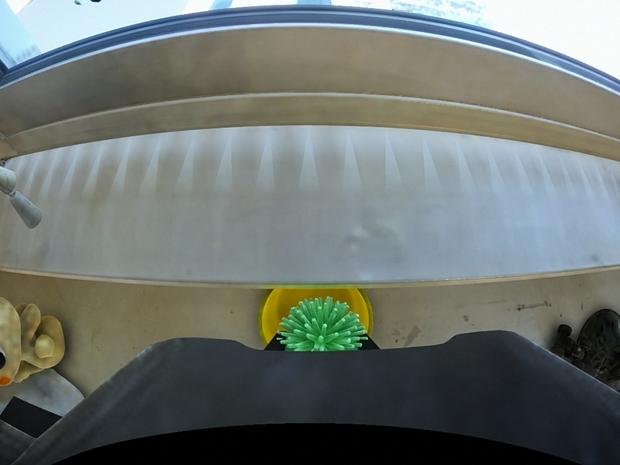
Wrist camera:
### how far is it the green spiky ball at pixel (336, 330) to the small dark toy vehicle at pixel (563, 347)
0.193 meters.

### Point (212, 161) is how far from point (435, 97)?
0.115 meters.

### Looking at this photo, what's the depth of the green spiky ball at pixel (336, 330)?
0.123 meters.

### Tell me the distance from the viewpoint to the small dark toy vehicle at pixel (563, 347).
0.174 meters.

